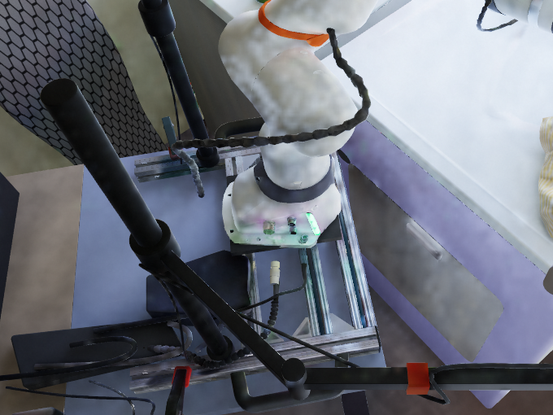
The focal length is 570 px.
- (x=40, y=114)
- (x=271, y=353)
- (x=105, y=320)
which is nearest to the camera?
(x=271, y=353)

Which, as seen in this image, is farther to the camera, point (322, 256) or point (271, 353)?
point (322, 256)

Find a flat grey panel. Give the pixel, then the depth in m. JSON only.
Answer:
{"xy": [428, 282], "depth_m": 1.461}

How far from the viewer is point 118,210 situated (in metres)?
0.58

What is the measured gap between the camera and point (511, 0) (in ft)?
3.18

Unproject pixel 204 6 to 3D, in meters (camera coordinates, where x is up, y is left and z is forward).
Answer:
(0.529, 0.189, 1.506)

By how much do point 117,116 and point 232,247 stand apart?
3.683 ft

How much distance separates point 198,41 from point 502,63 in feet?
3.02

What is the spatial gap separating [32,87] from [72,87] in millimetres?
1418

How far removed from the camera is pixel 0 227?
1.19 metres

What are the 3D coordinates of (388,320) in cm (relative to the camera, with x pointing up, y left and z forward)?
(-37.1, -36.9, 186.2)

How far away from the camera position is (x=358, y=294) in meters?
1.05

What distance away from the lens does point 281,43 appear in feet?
2.46

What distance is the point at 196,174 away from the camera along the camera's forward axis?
3.055 feet

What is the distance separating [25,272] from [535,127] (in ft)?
3.51

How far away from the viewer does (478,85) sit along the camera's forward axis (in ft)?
3.86

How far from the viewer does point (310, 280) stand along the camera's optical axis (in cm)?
106.3

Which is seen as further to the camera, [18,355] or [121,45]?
[121,45]
